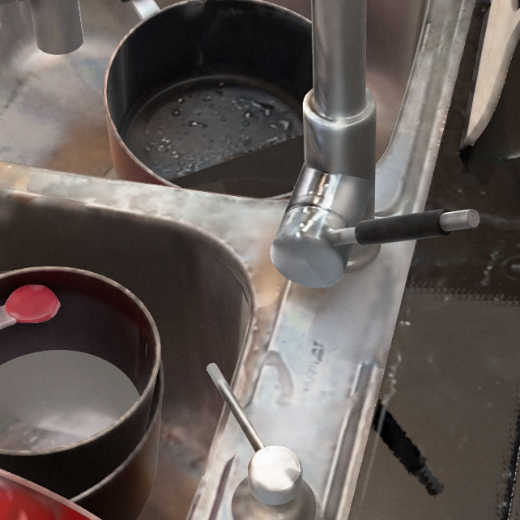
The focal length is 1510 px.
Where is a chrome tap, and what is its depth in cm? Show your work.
Location: (352, 172)
Endpoints: (302, 103), (376, 112)
Size in pixels = √((376 − 302)² + (112 − 103)²) = 75 px
True size ≈ 4.0 cm
Depth = focal length × true size / size in pixels = 1510 × 4.0 / 75 = 80.5 cm
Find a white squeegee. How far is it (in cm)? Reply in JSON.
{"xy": [507, 22], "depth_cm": 93.8}
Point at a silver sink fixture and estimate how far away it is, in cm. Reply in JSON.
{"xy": [268, 475], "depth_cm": 74.3}
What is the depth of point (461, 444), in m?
0.774
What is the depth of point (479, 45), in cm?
98.5
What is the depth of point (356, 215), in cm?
83.0
